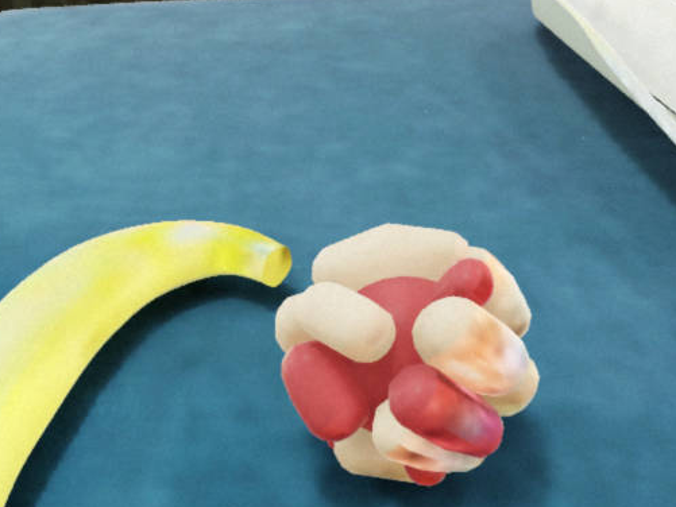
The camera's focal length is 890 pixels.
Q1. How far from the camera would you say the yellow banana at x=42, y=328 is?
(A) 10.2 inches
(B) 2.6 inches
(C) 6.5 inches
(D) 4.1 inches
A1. (A)

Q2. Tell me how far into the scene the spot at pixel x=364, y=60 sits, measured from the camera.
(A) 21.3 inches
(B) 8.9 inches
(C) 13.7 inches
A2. (A)

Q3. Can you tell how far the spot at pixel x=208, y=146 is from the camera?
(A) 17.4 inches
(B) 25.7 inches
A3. (A)

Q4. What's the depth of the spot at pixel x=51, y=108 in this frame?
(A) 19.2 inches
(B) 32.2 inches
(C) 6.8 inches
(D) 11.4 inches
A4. (A)

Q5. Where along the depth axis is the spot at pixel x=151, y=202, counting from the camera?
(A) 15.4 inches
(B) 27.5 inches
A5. (A)

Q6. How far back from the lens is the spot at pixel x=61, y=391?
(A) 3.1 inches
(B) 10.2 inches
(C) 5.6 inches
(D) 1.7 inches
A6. (B)

